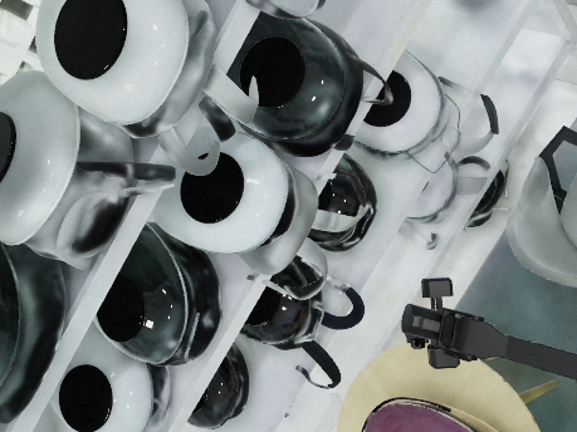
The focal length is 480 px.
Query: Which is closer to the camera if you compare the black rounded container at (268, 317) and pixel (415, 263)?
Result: the black rounded container at (268, 317)
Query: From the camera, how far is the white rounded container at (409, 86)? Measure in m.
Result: 1.40 meters
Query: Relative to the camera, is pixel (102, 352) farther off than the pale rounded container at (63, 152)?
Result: yes
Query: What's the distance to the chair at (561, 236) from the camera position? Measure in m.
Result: 1.46 meters
